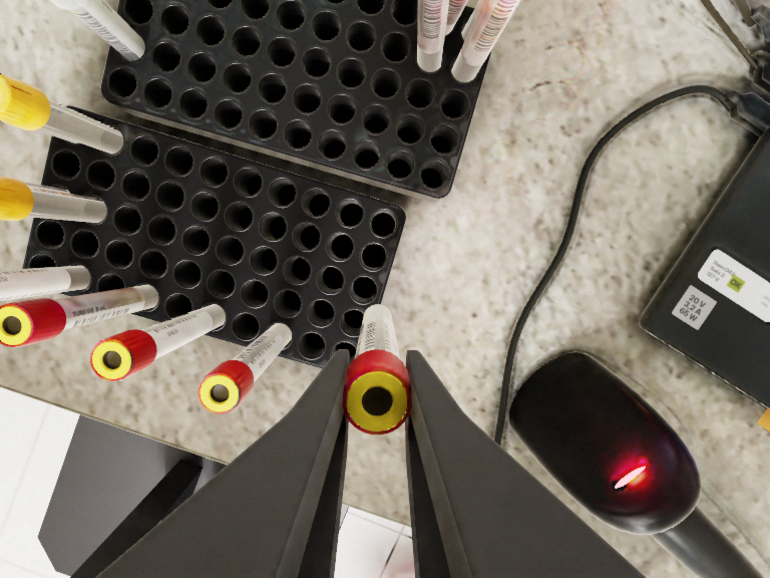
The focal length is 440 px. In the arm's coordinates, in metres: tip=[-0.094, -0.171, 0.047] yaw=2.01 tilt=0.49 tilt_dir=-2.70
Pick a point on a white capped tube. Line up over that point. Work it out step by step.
White capped tube: at (109, 22)
Spot straight below the gripper: (378, 342)
Gap right in the picture ~ -0.115 m
Gap up in the picture ~ 0.124 m
Picture right, in the arm's axes = (cos(yaw), sin(yaw)) = (cos(2.01), sin(2.01)) = (-0.425, 0.905)
Picture up, in the arm's axes = (-sin(yaw), cos(yaw)) = (-0.905, -0.425)
Move = gap right * picture right + gap up * picture up = -0.115 * (-0.425, 0.905) + 0.124 * (-0.905, -0.425) = (-0.063, -0.157) m
Goal = tip + move = (-0.094, -0.171) + (-0.063, -0.157) = (-0.157, -0.328) m
Distance to move = sqrt((-0.063)**2 + (-0.157)**2) = 0.169 m
Already lined up (within 0.02 m)? 0.169 >= 0.02, so no
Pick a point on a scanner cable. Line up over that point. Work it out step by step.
Scanner cable: at (505, 383)
Spot straight below the gripper: (378, 342)
Gap right in the picture ~ 0.074 m
Gap up in the picture ~ -0.047 m
Picture right, in the arm's axes = (cos(yaw), sin(yaw)) = (cos(2.01), sin(2.01)) = (-0.425, 0.905)
Picture up, in the arm's axes = (-sin(yaw), cos(yaw)) = (-0.905, -0.425)
Move = gap right * picture right + gap up * picture up = 0.074 * (-0.425, 0.905) + (-0.047) * (-0.905, -0.425) = (0.011, 0.087) m
Goal = tip + move = (-0.094, -0.171) + (0.011, 0.087) = (-0.083, -0.084) m
Distance to move = sqrt(0.011**2 + 0.087**2) = 0.088 m
Already lined up (within 0.02 m)? 0.088 >= 0.02, so no
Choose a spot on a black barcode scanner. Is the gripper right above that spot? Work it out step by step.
Black barcode scanner: at (575, 416)
Spot straight below the gripper: (378, 342)
Gap right in the picture ~ 0.102 m
Gap up in the picture ~ -0.054 m
Picture right, in the arm's axes = (cos(yaw), sin(yaw)) = (cos(2.01), sin(2.01)) = (-0.425, 0.905)
Picture up, in the arm's axes = (-sin(yaw), cos(yaw)) = (-0.905, -0.425)
Move = gap right * picture right + gap up * picture up = 0.102 * (-0.425, 0.905) + (-0.054) * (-0.905, -0.425) = (0.006, 0.115) m
Goal = tip + move = (-0.094, -0.171) + (0.006, 0.115) = (-0.088, -0.056) m
Distance to move = sqrt(0.006**2 + 0.115**2) = 0.115 m
Lined up (within 0.02 m)? 0.115 >= 0.02, so no
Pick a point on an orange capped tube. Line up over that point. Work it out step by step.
Orange capped tube: at (11, 201)
Spot straight below the gripper: (378, 342)
Gap right in the picture ~ -0.138 m
Gap up in the picture ~ 0.046 m
Picture right, in the arm's axes = (cos(yaw), sin(yaw)) = (cos(2.01), sin(2.01)) = (-0.425, 0.905)
Picture up, in the arm's axes = (-sin(yaw), cos(yaw)) = (-0.905, -0.425)
Move = gap right * picture right + gap up * picture up = -0.138 * (-0.425, 0.905) + 0.046 * (-0.905, -0.425) = (0.017, -0.144) m
Goal = tip + move = (-0.094, -0.171) + (0.017, -0.144) = (-0.077, -0.315) m
Distance to move = sqrt(0.017**2 + (-0.144)**2) = 0.145 m
Already lined up (within 0.02 m)? 0.145 >= 0.02, so no
